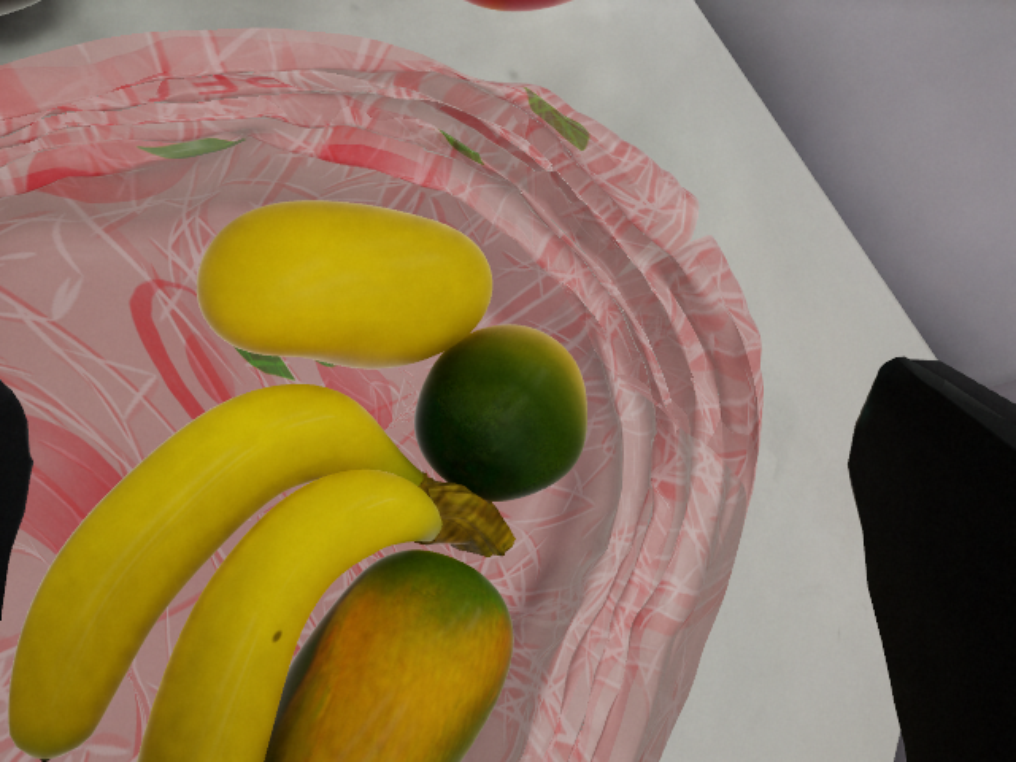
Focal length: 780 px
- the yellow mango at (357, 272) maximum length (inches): 4.5
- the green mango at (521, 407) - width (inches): 2.9
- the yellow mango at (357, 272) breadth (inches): 2.5
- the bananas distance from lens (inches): 10.6
